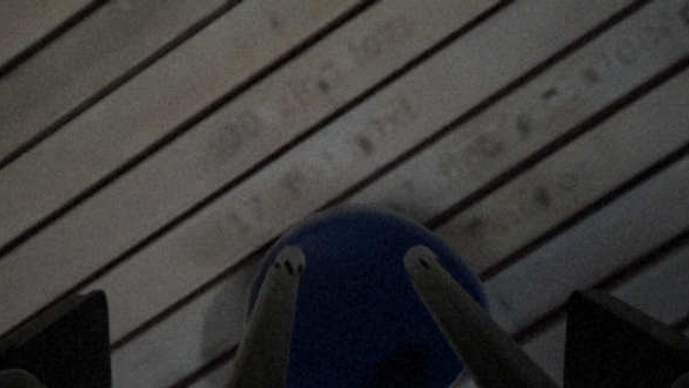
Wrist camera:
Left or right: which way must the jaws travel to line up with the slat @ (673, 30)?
Right.
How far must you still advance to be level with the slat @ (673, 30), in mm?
Around 60 millimeters.
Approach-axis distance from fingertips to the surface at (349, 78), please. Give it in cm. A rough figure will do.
Around 6 centimeters.
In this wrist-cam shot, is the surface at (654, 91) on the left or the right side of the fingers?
Right.
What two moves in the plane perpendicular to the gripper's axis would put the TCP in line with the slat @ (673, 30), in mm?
98 millimeters right; 69 millimeters up.
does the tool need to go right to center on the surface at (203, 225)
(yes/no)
No.
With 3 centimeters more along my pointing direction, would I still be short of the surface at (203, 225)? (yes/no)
Yes.
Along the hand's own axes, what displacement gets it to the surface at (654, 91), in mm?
94 millimeters right; 52 millimeters up; 60 millimeters forward.
